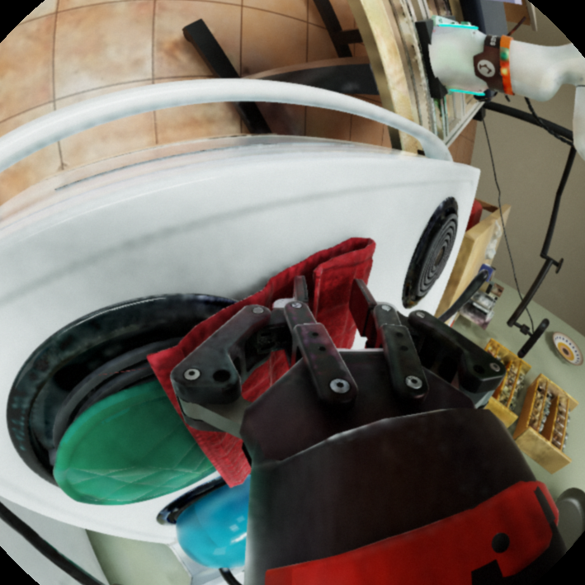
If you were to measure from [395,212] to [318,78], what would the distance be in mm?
460

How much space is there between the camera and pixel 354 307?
16.3 cm

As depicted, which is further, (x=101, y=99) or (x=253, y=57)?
(x=253, y=57)

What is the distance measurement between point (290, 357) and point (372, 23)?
0.517 metres

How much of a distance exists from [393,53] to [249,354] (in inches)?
21.68

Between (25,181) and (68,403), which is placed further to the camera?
(25,181)

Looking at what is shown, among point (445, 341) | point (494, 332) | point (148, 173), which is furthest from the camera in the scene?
point (494, 332)

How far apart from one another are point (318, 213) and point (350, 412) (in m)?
0.127

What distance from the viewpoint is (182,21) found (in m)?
0.522

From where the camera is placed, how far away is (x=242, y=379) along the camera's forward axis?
10.8cm

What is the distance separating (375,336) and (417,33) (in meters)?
0.549

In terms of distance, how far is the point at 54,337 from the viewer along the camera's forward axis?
0.279ft

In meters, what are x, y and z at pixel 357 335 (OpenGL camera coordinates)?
(0.078, -0.051, -0.306)

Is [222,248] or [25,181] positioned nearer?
[222,248]

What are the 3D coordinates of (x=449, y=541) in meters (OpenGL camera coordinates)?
(0.021, -0.033, -0.019)

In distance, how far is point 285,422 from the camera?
6.8 cm

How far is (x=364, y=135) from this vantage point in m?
1.394

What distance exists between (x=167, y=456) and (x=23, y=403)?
10.2 cm

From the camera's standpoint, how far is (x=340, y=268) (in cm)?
17.0

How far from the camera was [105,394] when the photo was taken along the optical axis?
108mm

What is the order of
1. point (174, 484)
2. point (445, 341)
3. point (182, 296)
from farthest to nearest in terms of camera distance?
point (174, 484) > point (182, 296) > point (445, 341)

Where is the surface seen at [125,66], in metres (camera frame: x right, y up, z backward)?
(-0.553, 0.765, -0.517)

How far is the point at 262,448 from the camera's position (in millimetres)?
60
